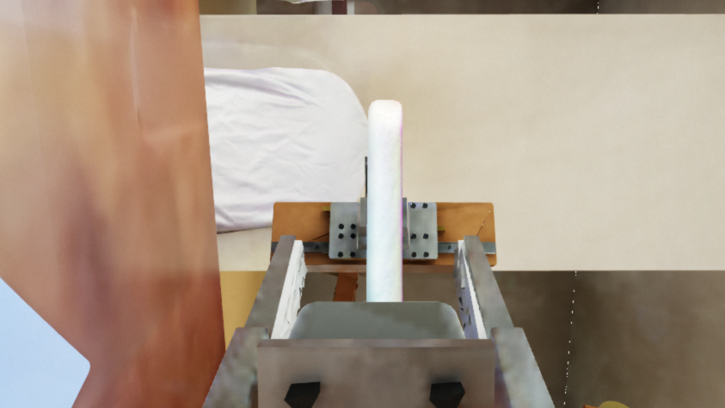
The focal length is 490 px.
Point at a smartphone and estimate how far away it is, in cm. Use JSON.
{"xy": [391, 151], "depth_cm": 14.4}
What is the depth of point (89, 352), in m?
0.350
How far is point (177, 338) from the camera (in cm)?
50.1
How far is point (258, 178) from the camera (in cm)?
118.9
